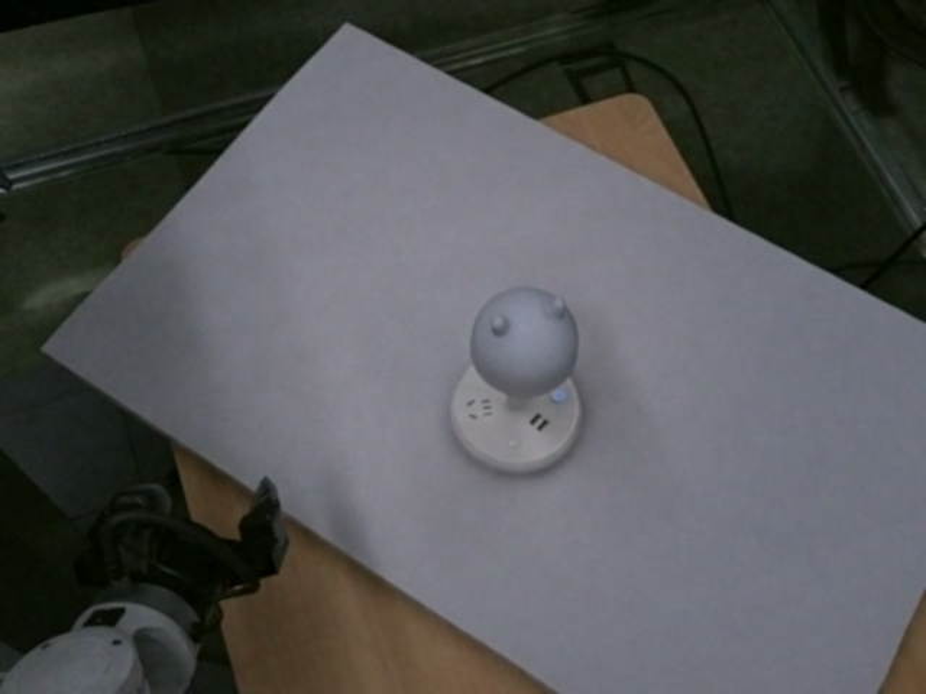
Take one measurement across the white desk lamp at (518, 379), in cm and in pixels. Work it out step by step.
Real size ≈ 10.3 cm
Endpoints: (460, 379), (571, 379)
Apparent size = 571 - 460 = 111 px
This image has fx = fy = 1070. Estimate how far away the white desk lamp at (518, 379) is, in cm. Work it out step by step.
Depth = focal length * real size / apparent size = 1070 * 10.3 / 111 = 99.3 cm
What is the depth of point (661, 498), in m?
0.97
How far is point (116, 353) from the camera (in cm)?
102.8
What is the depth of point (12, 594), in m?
1.14
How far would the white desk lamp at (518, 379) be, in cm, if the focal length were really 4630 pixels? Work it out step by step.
Depth = focal length * real size / apparent size = 4630 * 10.3 / 111 = 429.6 cm
